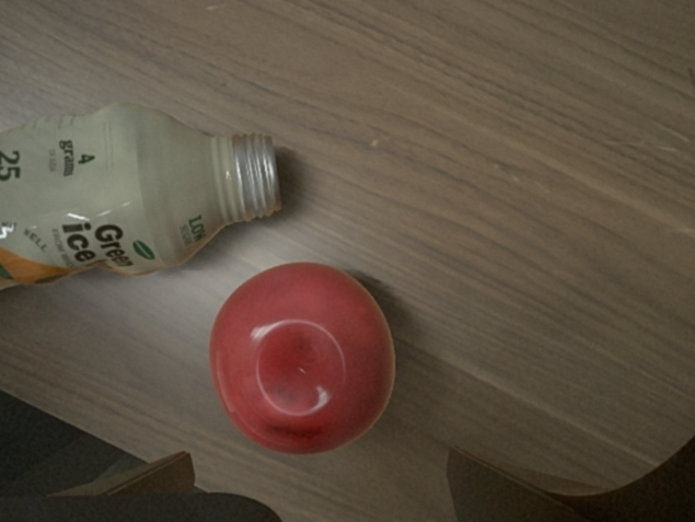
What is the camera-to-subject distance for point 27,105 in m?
0.263

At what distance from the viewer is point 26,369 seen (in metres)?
0.261

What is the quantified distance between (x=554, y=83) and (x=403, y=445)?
18.9 cm

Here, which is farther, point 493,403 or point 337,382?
point 493,403

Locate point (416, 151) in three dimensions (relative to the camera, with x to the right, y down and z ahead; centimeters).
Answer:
(3.3, -5.2, 26.5)

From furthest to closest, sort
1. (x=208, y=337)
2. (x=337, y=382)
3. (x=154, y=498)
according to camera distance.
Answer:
(x=208, y=337)
(x=337, y=382)
(x=154, y=498)

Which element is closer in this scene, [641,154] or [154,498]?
[154,498]

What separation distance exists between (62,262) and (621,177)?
0.250 metres

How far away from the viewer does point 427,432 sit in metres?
0.263

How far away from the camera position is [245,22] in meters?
0.265

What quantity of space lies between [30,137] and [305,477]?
0.191 m

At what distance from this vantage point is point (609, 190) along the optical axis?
26.6cm

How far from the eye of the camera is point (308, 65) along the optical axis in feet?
0.869

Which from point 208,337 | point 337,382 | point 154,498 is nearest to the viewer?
point 154,498

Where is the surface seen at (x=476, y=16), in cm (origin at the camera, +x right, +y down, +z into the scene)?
(6.2, -11.7, 26.6)

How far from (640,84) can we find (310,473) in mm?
245

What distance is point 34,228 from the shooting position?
0.197m

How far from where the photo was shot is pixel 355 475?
26.2cm

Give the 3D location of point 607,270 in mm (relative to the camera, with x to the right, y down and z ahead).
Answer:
(125, 5, 265)

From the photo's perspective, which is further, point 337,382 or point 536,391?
point 536,391

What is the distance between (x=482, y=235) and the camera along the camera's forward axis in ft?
0.869

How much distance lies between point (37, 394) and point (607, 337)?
0.909 ft

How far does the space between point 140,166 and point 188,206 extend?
0.022 metres
